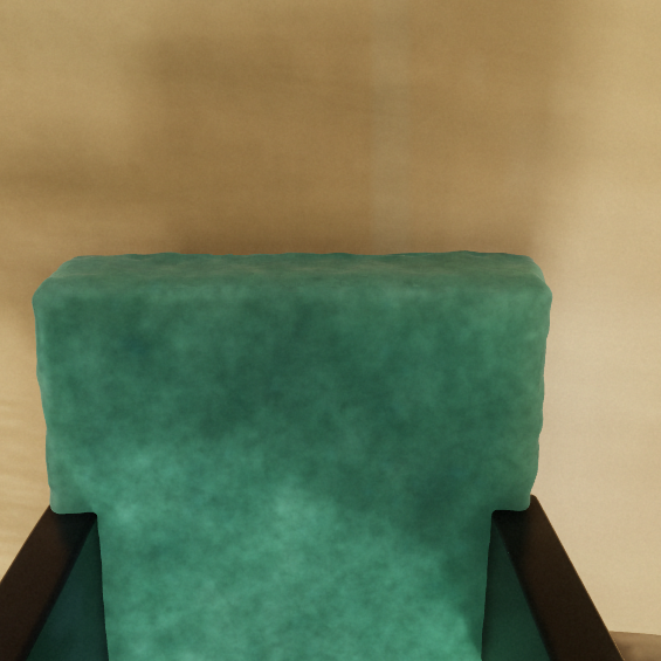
Using depth, how far is the spot at pixel (104,236) from the spot at pixel (107,510)? -> 0.056 m.
Using depth, how far is the spot at pixel (515,447) from the spot at pixel (577,234)? -> 0.055 m.
Using depth, how far is the spot at pixel (579,451) from the spot at pixel (326,117)? -> 0.077 m.
How far is the spot at pixel (326,117) from me, looking through this camera? -> 0.136 m.
Of the spot at pixel (579,451) and the spot at pixel (107,510), is the latter farther from the camera? Return a boolean. -> False
